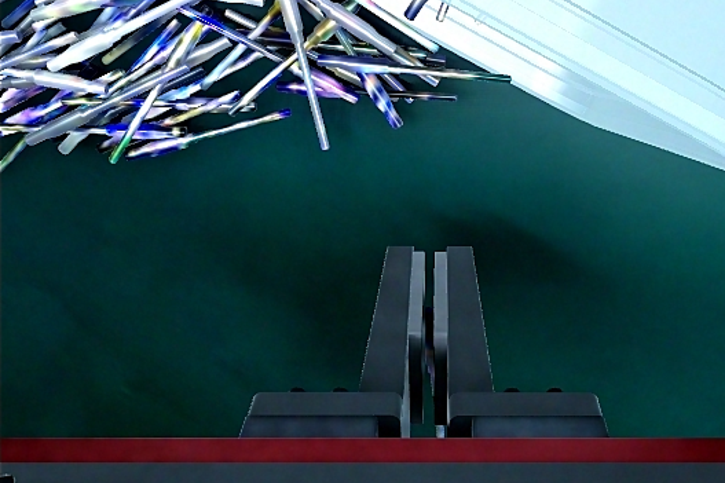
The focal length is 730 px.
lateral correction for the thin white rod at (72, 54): left
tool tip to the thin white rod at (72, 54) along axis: 0.021 meters
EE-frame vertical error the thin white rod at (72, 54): up: 0.059 meters
